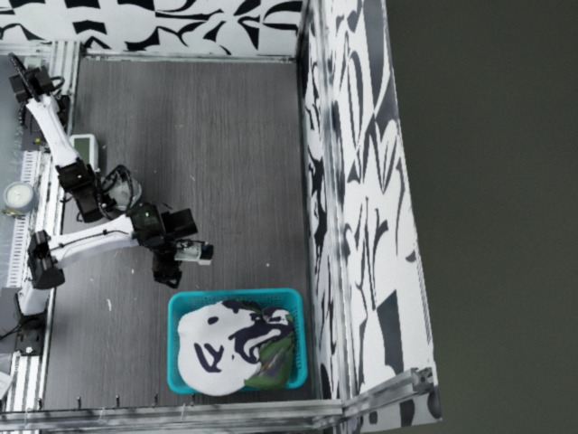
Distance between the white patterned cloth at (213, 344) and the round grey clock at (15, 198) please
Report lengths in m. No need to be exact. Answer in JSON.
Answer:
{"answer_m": 0.7}
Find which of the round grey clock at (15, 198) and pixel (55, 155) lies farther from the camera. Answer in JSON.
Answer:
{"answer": "round grey clock at (15, 198)"}
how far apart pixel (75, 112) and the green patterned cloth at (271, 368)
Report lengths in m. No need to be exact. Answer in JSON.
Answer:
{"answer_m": 1.0}
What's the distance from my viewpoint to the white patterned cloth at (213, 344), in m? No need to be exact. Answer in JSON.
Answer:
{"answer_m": 1.6}
